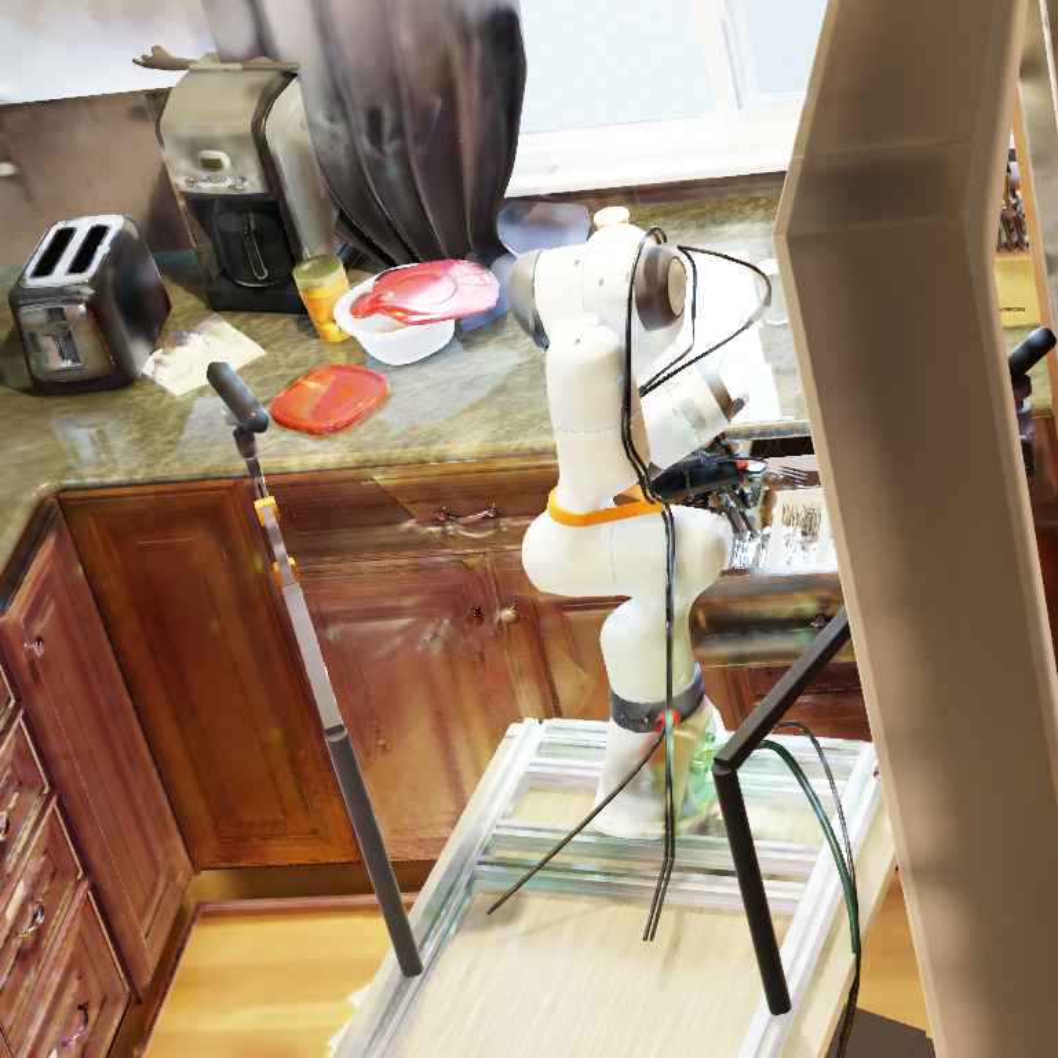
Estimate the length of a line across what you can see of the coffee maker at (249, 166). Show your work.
Real span ≈ 39.3 cm
Opposite edges: (219, 70), (296, 313)
Span in pixels = sqrt((296 - 219)^2 + (313 - 70)^2) = 255 px
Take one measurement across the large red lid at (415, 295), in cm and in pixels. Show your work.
Real span ≈ 23.4 cm
Opposite edges: (350, 308), (497, 280)
Span in pixels = sqrt((497 - 350)^2 + (308 - 280)^2) = 150 px
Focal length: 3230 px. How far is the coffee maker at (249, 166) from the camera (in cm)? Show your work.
Depth = focal length * real span / span in pixels = 3230 * 39.3 / 255 = 497.8 cm
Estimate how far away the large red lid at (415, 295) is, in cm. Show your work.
Depth = focal length * real span / span in pixels = 3230 * 23.4 / 150 = 503.9 cm
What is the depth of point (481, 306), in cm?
482.0
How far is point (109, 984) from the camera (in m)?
4.969
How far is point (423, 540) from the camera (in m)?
4.778
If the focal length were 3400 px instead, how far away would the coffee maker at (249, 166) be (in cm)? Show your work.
Depth = focal length * real span / span in pixels = 3400 * 39.3 / 255 = 524.0 cm
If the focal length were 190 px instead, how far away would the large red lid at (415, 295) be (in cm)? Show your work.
Depth = focal length * real span / span in pixels = 190 * 23.4 / 150 = 29.6 cm
